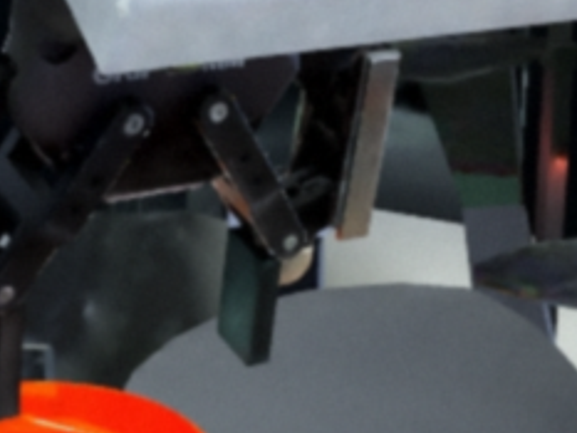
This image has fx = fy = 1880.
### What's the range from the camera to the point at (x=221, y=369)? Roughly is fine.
1.8 m

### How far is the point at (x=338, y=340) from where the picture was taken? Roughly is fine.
1.9 m

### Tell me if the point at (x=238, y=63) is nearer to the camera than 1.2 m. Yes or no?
yes

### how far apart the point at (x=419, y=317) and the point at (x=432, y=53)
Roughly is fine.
0.3 m

